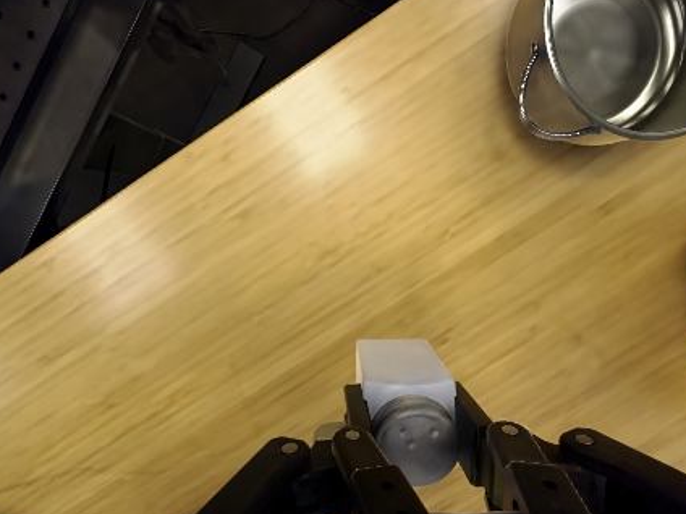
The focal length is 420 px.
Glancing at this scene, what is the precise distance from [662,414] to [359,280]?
24.3 centimetres

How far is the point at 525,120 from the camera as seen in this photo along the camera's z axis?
0.226 m

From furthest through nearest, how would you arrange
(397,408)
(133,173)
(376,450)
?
1. (133,173)
2. (397,408)
3. (376,450)

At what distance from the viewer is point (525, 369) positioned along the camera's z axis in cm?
29.2

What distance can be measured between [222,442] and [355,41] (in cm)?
27.2

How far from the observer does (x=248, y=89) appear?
0.946 meters

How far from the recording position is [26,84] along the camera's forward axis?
0.309 metres

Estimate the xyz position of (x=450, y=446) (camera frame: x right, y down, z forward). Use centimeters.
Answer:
(3.5, 6.3, 13.7)

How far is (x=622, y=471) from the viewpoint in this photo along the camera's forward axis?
105mm

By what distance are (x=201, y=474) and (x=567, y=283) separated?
28.2cm

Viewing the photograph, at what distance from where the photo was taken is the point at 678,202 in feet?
0.946

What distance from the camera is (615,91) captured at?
10.74 inches

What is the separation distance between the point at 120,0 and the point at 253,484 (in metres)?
0.371

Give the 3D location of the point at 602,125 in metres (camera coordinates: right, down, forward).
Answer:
(0.128, -0.065, 0.219)

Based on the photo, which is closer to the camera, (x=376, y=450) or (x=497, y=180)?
(x=376, y=450)

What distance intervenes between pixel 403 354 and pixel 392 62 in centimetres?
17.8

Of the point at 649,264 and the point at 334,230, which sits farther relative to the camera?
the point at 649,264

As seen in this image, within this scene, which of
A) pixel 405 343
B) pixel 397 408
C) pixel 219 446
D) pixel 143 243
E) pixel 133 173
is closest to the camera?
pixel 397 408

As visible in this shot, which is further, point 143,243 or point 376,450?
point 143,243

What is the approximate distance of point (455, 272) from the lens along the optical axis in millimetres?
278

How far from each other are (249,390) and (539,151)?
0.801 feet

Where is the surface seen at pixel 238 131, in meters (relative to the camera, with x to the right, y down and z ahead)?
(-0.065, -0.075, 0.254)

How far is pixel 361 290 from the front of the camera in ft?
0.897
